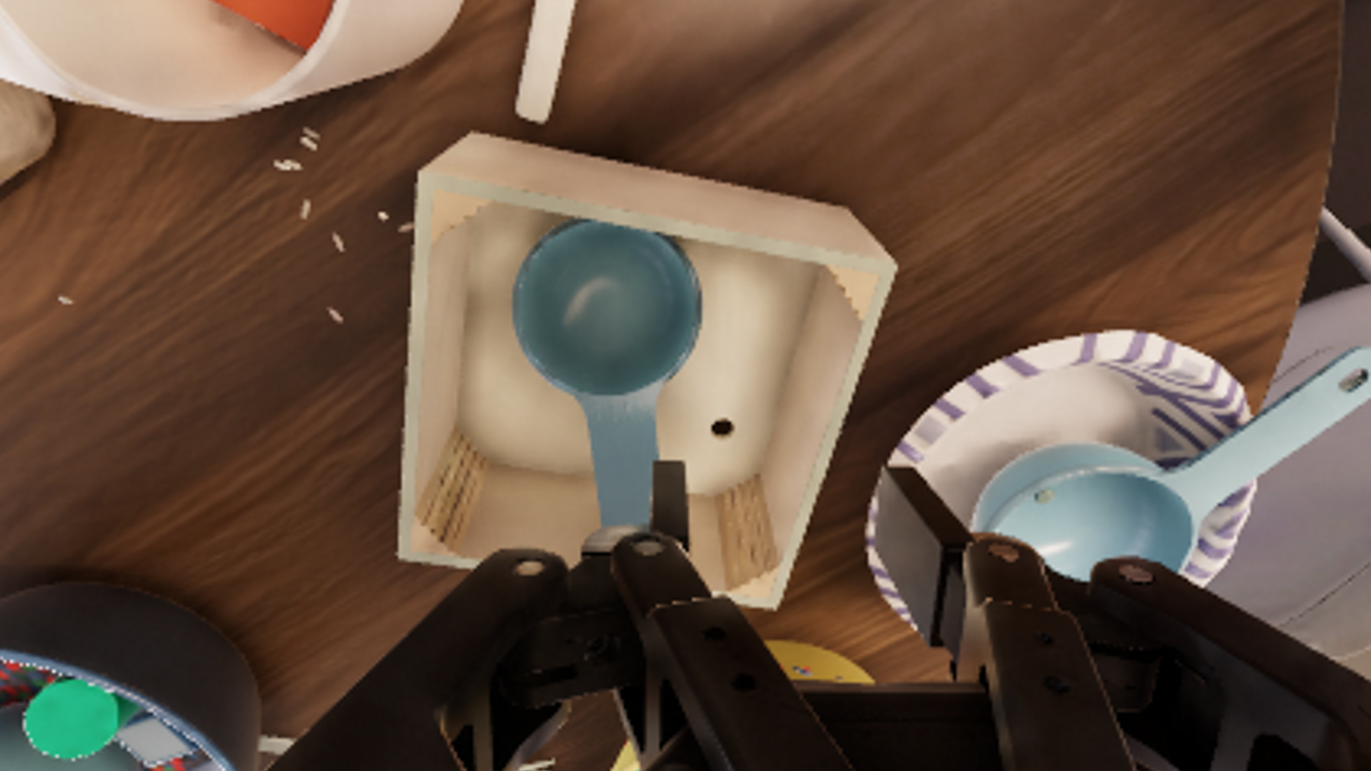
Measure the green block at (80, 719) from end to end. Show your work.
Actual span ≈ 2.9 cm
Endpoints: (47, 686), (105, 744)
Span in pixels = √((105 - 47)² + (744 - 686)²) = 82 px
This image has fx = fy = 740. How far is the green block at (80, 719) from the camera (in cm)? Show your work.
Depth = focal length · actual span / span in pixels = 740 · 2.9 / 82 = 26.2 cm
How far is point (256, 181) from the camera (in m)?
0.252
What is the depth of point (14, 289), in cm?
26.6
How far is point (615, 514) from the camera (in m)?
0.246
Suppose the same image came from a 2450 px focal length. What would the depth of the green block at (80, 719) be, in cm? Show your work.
Depth = focal length · actual span / span in pixels = 2450 · 2.9 / 82 = 86.6 cm
